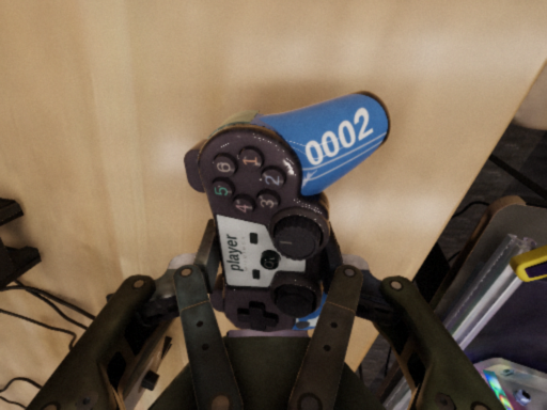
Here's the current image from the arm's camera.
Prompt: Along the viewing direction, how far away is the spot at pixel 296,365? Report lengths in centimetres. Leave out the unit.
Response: 9.6

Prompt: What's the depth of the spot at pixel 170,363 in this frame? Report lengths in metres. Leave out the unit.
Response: 0.332

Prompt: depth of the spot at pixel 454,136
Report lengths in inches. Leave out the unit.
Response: 6.4

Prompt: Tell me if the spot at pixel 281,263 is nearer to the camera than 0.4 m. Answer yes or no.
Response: Yes

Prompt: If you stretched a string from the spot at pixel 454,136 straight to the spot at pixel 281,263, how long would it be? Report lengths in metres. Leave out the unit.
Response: 0.119

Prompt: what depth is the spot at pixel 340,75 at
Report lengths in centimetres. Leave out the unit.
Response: 15.3

